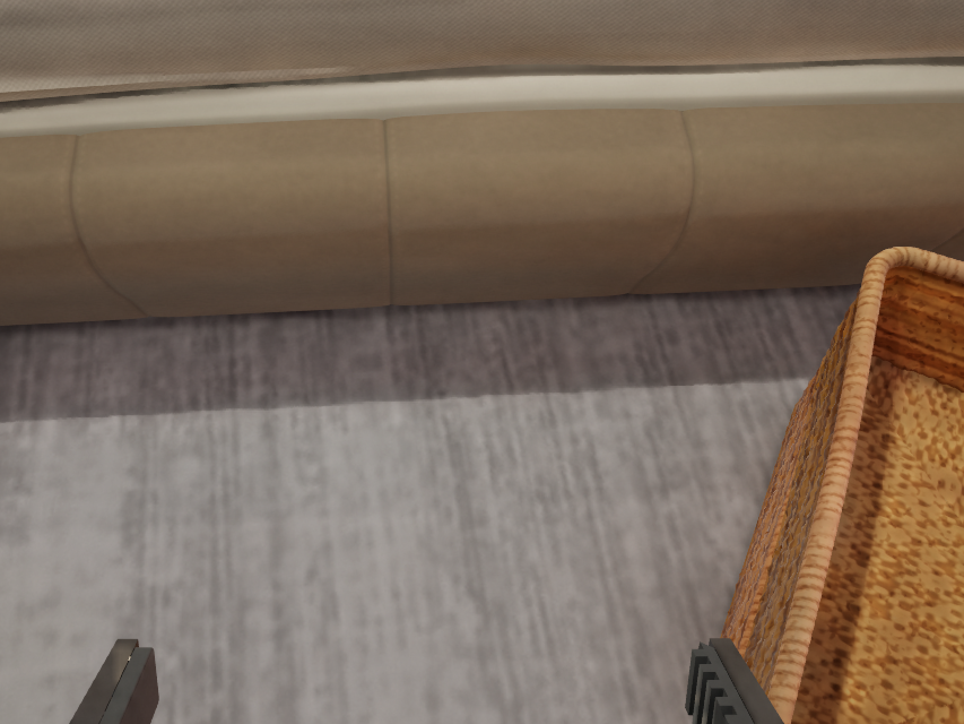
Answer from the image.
gripper has to go left to reach the spot at (776, 655)?
No.
Side of the spot at (802, 606) with respect to the end effector: left or right?
Right.
Tell me how much farther the gripper must advance to line up with the spot at (802, 606). (Unit: centimeters)
29.6 cm.
if the hand moves 60 cm straight ahead, does it still fall short of the spot at (776, 655)
No.
